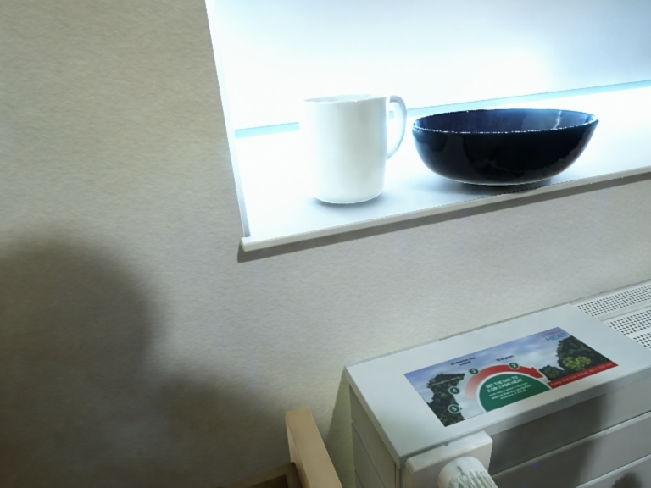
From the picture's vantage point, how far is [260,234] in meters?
0.38

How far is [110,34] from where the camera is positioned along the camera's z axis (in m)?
0.29

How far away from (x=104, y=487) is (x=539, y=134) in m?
0.53

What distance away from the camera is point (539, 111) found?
0.51 metres

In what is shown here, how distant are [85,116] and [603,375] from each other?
507 millimetres

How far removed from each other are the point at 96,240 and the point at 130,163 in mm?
67

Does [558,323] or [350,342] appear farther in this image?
[558,323]

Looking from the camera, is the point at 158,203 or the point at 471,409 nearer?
the point at 158,203

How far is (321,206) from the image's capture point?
0.44 metres

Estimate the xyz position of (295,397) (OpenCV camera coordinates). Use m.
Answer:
(-0.032, 0.164, 0.453)

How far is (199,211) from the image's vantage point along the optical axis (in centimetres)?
35.1

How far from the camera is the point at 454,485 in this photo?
1.101 feet

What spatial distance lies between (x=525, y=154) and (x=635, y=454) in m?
0.37

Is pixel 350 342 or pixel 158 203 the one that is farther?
pixel 350 342

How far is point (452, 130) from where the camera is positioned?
538 mm

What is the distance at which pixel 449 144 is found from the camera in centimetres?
40.5

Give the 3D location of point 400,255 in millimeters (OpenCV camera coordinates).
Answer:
(76, 12, 432)

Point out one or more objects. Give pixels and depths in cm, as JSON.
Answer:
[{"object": "white mug", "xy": [332, 148], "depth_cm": 40.2}, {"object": "dark blue bowl", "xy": [503, 141], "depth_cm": 37.8}]
